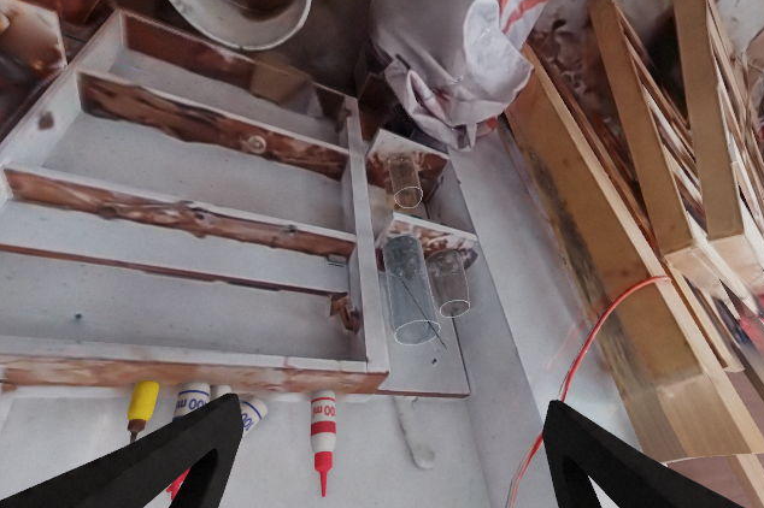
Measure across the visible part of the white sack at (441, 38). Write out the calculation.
Physical span ≈ 42.7 cm
Opposite edges: (368, 19), (531, 62)
Apparent span = sqrt((531 - 368)^2 + (62 - 19)^2) = 169 px
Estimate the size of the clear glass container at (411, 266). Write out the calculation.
Physical span ≈ 21.9 cm
Opposite edges: (394, 234), (421, 344)
Apparent span = sqrt((421 - 394)^2 + (344 - 234)^2) = 113 px
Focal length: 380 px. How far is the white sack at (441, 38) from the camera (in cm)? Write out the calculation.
Distance = focal length * physical span / apparent span = 380 * 42.7 / 169 = 96.0 cm
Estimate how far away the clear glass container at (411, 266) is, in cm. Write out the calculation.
Distance = focal length * physical span / apparent span = 380 * 21.9 / 113 = 73.6 cm
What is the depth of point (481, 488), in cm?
68.9
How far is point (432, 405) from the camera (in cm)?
74.7
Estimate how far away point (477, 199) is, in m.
0.916
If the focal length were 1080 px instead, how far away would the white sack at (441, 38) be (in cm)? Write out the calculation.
Distance = focal length * physical span / apparent span = 1080 * 42.7 / 169 = 272.9 cm
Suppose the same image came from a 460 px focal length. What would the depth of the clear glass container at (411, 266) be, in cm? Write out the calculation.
Distance = focal length * physical span / apparent span = 460 * 21.9 / 113 = 89.2 cm
